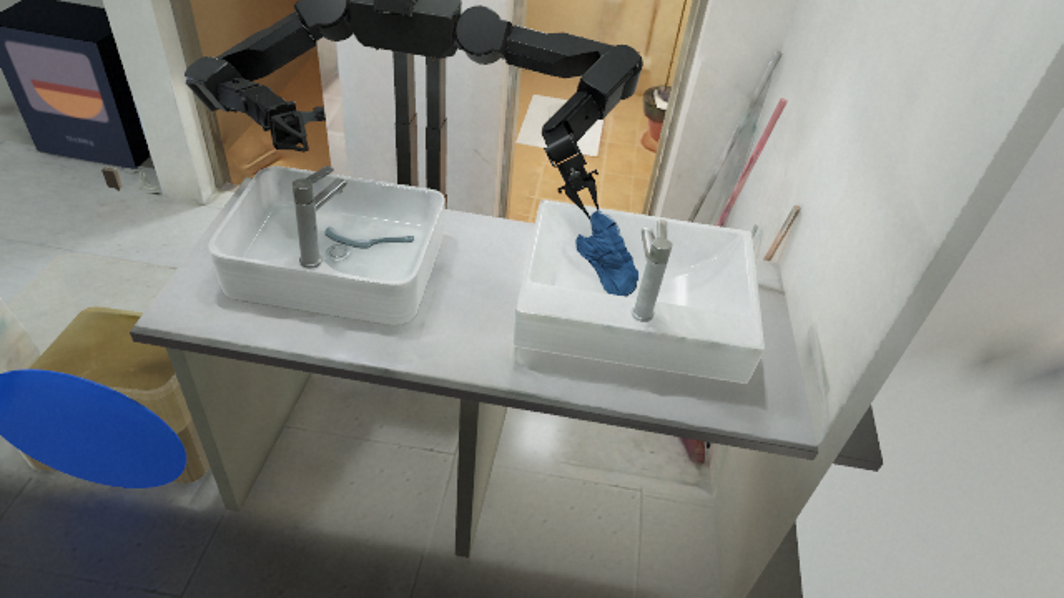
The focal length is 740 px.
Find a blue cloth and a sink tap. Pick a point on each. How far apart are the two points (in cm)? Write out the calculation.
Blue cloth: pixel (604, 245), depth ≈ 169.2 cm
Sink tap: pixel (650, 271), depth ≈ 149.4 cm
Difference in the image plane ≈ 10.1 cm
Depth difference = 169.2 - 149.4 = 19.8 cm
Straight-line distance = sqrt(difference in the image plane^2 + depth difference^2) = sqrt(10.1^2 + 19.8^2) = 22.2 cm
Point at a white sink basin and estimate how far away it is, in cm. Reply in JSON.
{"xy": [265, 286], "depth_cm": 168.6}
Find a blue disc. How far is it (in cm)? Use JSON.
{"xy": [60, 414], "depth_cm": 196.4}
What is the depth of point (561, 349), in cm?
164.5
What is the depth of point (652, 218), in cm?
185.9
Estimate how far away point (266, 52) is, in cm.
188.0
